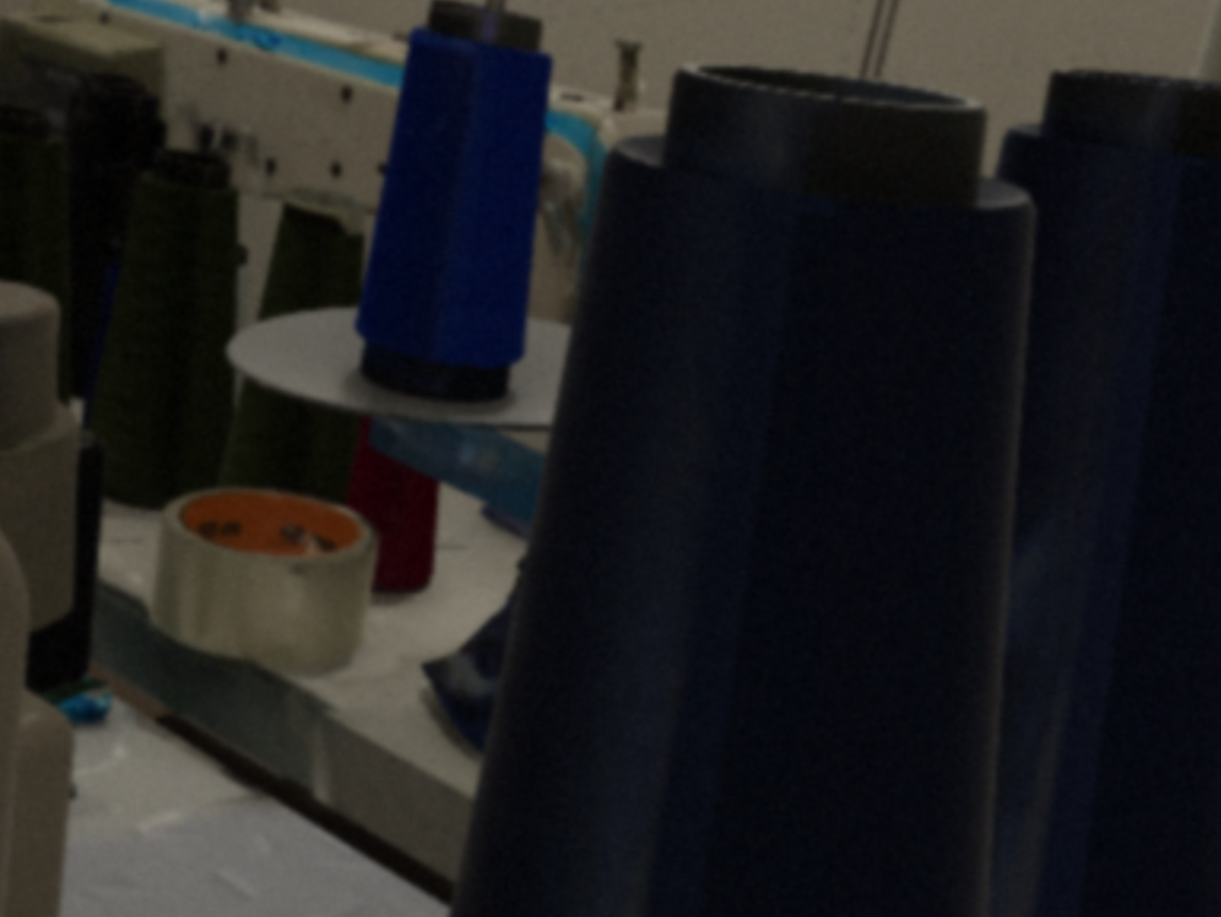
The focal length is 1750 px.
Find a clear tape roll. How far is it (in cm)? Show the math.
Location: (226, 594)
Edge pixels: (155, 568), (370, 595)
Apparent size = sqrt((370 - 155)^2 + (595 - 568)^2) = 217 px
Physical size: about 8.9 cm
Distance from the camera = focal length * physical size / apparent size = 1750 * 8.9 / 217 = 71.8 cm
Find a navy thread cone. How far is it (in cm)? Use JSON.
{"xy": [765, 290], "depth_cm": 17.9}
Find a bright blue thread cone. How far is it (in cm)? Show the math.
Location: (407, 325)
Edge pixels: (380, 188), (535, 217)
Apparent size = sqrt((535 - 380)^2 + (217 - 188)^2) = 158 px
Physical size: about 4.7 cm
Distance from the camera = focal length * physical size / apparent size = 1750 * 4.7 / 158 = 52.1 cm
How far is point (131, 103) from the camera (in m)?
0.98
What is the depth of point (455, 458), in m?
0.53
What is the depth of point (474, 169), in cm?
51.1
